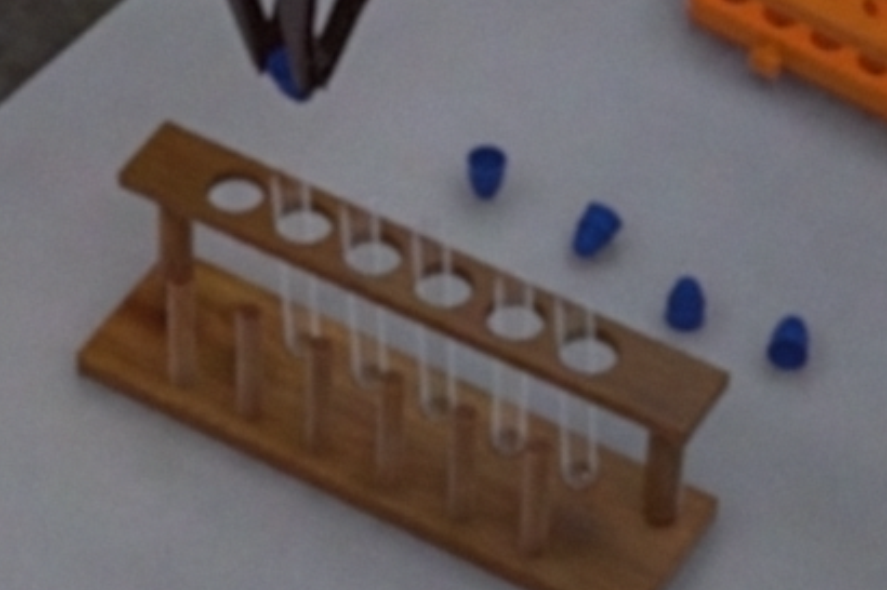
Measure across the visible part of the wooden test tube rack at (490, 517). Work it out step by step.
Actual size ≈ 23.4 cm
Edge pixels: (151, 267), (713, 522)
Size in the image = √((713 − 151)² + (522 − 267)²) = 617 px
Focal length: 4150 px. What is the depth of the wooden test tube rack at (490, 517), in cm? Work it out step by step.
Depth = focal length × actual size ÷ size in the image = 4150 × 23.4 ÷ 617 = 157.4 cm
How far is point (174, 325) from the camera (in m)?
1.539
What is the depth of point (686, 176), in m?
1.655
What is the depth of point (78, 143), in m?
1.678
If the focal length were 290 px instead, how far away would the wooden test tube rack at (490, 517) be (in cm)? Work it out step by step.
Depth = focal length × actual size ÷ size in the image = 290 × 23.4 ÷ 617 = 11.0 cm
